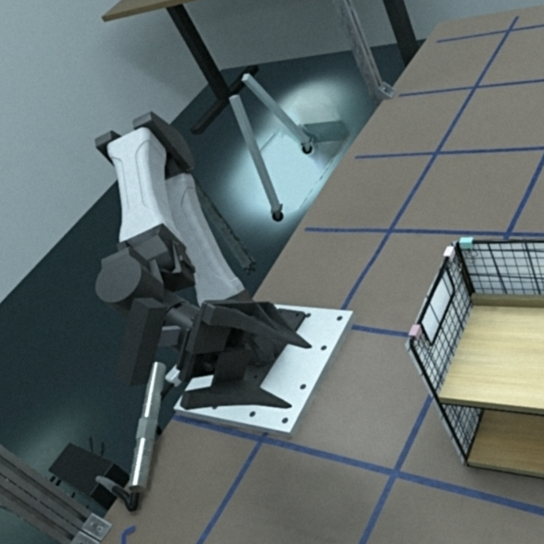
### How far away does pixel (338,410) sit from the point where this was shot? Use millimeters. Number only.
1009

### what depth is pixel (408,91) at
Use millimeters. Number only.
1648

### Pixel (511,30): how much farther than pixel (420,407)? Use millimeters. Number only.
701

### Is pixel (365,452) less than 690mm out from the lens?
No

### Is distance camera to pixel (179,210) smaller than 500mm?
No

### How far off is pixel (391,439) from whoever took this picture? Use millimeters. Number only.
921

